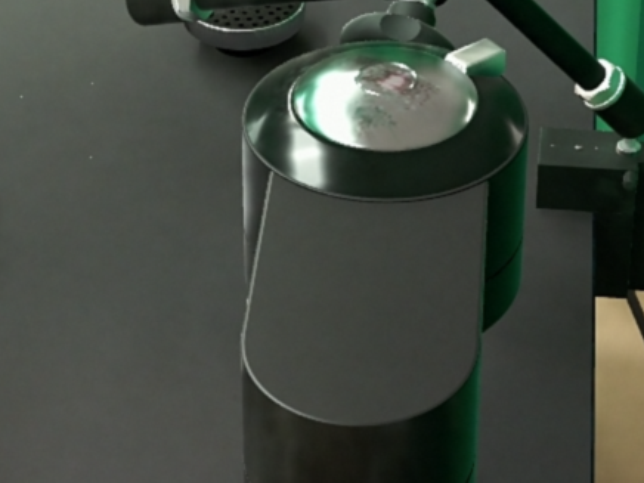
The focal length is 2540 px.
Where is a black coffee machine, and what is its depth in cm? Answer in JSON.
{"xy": [340, 296], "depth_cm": 111.3}
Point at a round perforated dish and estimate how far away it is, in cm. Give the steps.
Pixel: (253, 43)
Opposite edges: (202, 42), (301, 26)
Size in pixels = sqrt((301 - 202)^2 + (42 - 26)^2) = 100 px
Actual size ≈ 7.1 cm
Distance = focal length * actual size / size in pixels = 2540 * 7.1 / 100 = 180.3 cm
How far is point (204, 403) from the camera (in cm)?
149.8
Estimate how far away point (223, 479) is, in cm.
144.3
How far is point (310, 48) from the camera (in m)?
1.826
